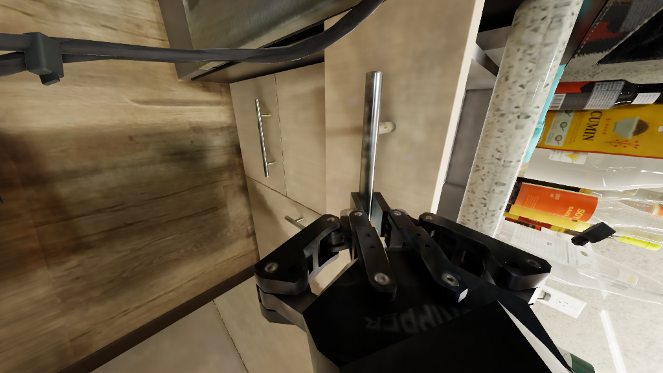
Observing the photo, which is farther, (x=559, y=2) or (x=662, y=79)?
(x=662, y=79)

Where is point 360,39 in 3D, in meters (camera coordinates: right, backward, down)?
(0.024, -0.163, -0.124)

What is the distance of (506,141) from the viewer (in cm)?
18.0

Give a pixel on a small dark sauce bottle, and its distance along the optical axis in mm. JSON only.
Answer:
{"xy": [592, 94], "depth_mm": 350}

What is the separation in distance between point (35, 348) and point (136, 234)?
1.249 feet

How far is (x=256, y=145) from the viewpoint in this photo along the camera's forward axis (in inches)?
24.45

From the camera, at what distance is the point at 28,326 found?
54.8 cm

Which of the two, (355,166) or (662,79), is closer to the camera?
(355,166)

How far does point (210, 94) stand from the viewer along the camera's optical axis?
709 millimetres

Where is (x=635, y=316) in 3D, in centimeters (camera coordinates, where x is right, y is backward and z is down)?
(85.0, -54.3, 36.5)

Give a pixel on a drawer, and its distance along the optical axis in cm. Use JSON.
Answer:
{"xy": [267, 151], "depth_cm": 57.7}

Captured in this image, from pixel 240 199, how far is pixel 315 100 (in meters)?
0.68

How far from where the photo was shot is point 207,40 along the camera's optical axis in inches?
14.52

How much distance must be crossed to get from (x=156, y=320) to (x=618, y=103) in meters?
1.43

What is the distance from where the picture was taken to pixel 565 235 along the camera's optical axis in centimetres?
43.9

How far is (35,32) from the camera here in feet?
0.22

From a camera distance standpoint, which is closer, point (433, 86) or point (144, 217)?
point (433, 86)

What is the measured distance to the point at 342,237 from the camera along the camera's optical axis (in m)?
0.12

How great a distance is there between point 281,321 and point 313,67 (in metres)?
0.40
